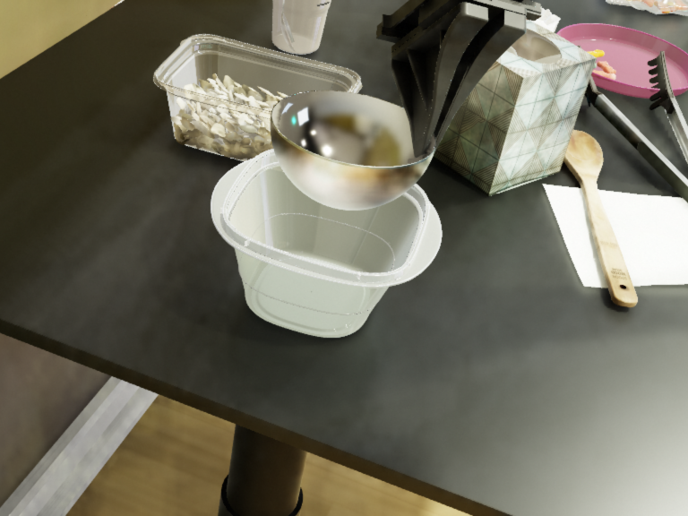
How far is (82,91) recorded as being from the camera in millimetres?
1018

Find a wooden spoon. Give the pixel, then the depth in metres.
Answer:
[580, 154], 1.068 metres

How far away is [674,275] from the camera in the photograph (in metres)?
0.913

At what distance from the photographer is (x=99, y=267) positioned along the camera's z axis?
79.4 cm

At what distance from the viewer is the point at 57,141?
0.934 metres

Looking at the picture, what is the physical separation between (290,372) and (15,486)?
0.841 m

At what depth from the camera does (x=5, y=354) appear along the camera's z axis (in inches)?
48.91

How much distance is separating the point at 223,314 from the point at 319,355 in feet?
0.274

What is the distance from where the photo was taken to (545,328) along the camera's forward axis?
82.6 cm

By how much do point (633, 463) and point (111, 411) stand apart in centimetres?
105.3

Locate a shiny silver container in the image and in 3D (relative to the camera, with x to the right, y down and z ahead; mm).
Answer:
[334, 131], at (-7, -100, 782)

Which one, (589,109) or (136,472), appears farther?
(136,472)

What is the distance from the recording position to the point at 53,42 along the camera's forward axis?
109.9 cm

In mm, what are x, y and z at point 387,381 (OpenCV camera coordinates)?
(33, 92, 742)

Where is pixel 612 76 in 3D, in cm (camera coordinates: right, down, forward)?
(33.4, -22.6, 124.1)

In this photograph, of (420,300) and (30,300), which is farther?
(420,300)

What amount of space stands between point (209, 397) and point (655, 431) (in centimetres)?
33.4

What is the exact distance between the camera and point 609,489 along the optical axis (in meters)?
0.692

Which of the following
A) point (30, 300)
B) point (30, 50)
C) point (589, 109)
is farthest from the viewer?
point (589, 109)
